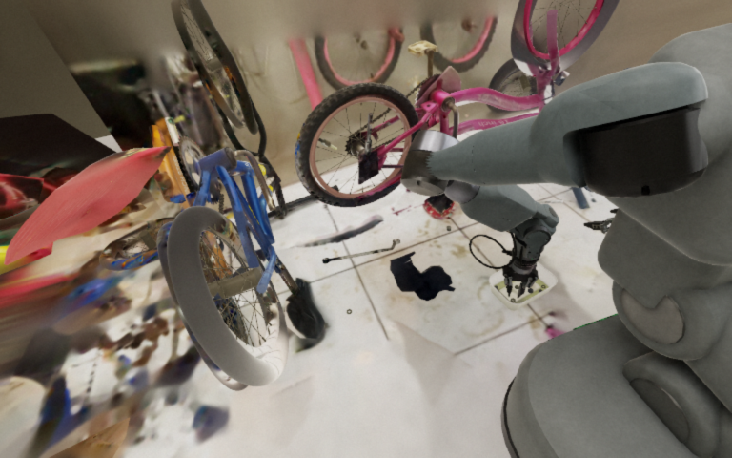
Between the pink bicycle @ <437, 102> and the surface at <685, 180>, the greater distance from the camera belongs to the pink bicycle @ <437, 102>.
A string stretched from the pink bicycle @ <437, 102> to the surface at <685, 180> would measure 86.6 cm.
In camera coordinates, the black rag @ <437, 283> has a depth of 113.3 cm.
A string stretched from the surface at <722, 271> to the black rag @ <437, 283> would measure 74.0 cm.
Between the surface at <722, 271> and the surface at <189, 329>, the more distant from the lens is the surface at <189, 329>.
